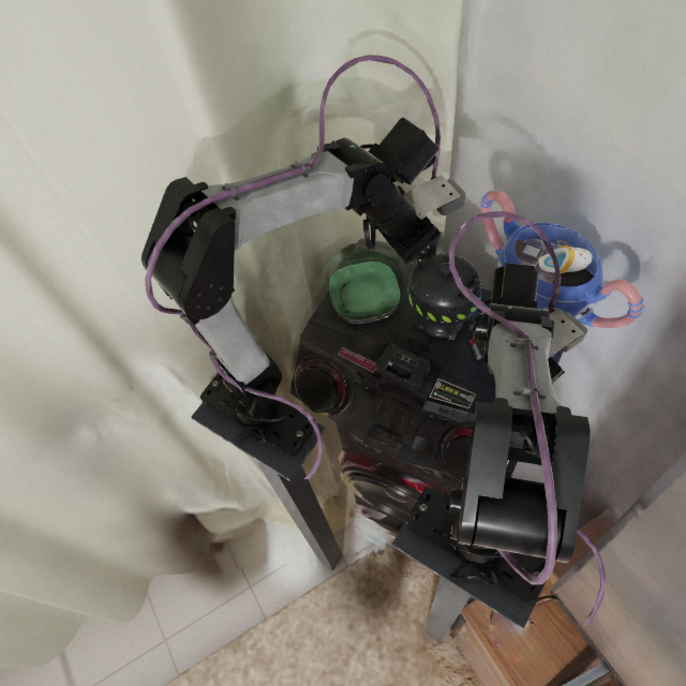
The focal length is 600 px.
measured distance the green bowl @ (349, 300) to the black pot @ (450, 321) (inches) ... 9.0
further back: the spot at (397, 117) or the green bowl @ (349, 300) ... green bowl @ (349, 300)
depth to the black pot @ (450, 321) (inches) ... 41.3
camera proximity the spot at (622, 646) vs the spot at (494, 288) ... spot at (494, 288)
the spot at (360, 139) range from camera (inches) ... 42.7
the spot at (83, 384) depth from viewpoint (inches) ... 42.4
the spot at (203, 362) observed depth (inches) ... 43.6
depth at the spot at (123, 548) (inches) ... 65.0
